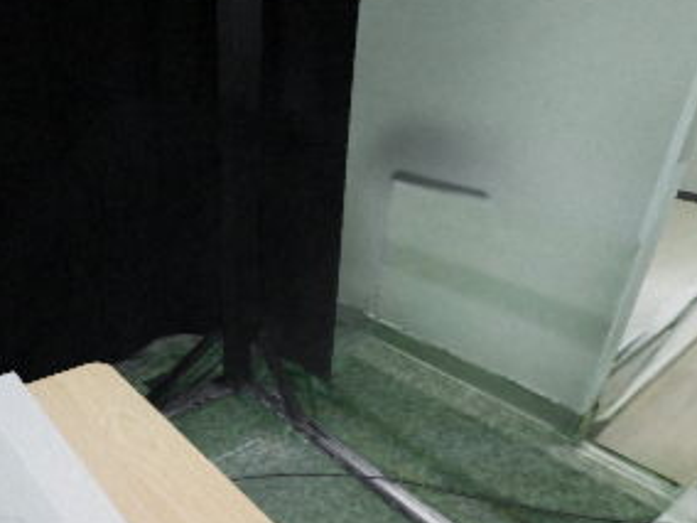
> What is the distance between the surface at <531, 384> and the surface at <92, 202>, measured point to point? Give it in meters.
1.2 metres
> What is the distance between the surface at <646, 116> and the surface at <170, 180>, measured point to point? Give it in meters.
1.1 metres
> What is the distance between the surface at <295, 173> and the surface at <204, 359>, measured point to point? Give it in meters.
0.7 metres
